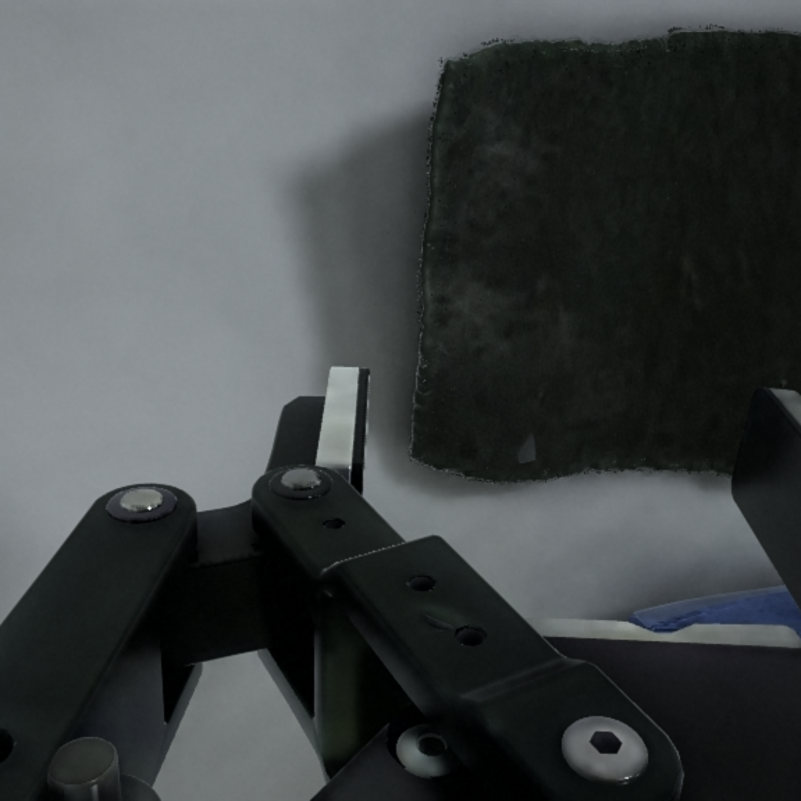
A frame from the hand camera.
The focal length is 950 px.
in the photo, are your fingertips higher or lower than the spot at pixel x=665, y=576 higher
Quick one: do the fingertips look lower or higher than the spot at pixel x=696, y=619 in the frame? higher
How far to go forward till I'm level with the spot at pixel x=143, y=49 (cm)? 9.2
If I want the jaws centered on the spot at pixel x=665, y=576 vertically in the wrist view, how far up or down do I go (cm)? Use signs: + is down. +10.2
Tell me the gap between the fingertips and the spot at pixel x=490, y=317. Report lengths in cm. 7.0
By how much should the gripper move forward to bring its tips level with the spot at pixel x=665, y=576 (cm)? 9.2
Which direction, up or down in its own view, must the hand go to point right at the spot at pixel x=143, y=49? up
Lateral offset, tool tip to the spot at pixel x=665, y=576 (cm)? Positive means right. +5.5
